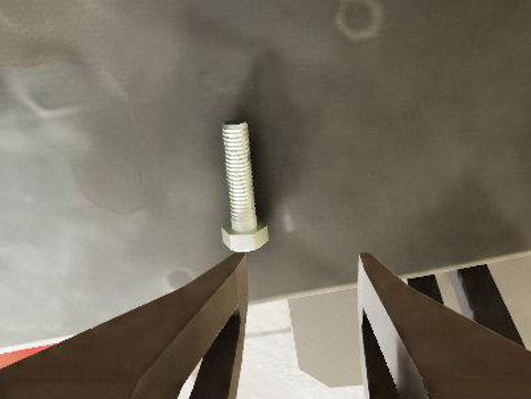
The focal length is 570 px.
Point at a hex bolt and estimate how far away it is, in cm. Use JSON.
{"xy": [236, 151], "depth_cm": 18.3}
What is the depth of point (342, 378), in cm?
122.9
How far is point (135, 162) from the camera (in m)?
0.195
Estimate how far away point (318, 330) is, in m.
1.176
